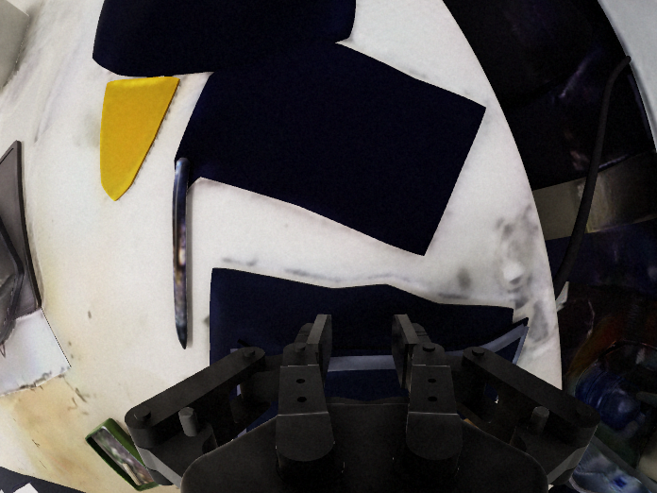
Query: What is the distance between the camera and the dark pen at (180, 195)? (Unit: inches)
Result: The depth is 7.3 in.
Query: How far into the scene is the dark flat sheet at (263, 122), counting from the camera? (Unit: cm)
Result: Close to 18.9 cm.
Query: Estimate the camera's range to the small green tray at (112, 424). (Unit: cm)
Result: Approximately 20.8 cm.
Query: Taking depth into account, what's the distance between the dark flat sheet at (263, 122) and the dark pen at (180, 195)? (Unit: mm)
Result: Close to 74 mm.
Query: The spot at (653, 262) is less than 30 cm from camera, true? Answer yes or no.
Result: No
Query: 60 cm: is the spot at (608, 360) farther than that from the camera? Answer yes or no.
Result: Yes
